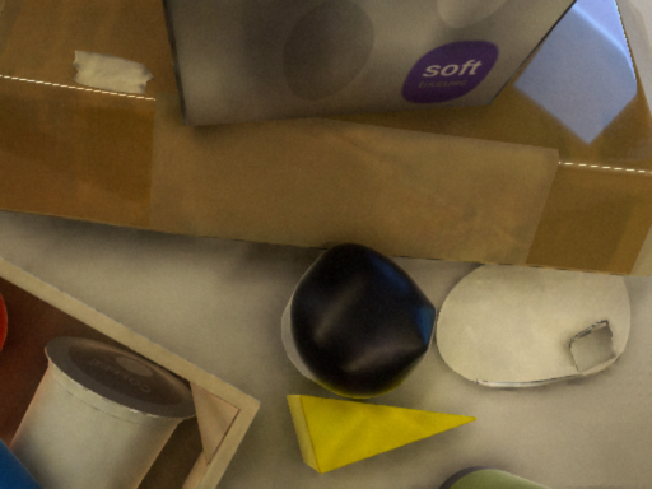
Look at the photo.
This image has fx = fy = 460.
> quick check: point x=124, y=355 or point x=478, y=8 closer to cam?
Point x=478, y=8.
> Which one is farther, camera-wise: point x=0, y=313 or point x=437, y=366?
Point x=437, y=366.
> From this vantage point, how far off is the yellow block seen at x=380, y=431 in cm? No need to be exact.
About 16 centimeters.
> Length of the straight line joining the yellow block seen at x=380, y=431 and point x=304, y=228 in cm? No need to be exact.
About 8 centimeters.
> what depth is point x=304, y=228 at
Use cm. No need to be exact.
About 17 centimeters.
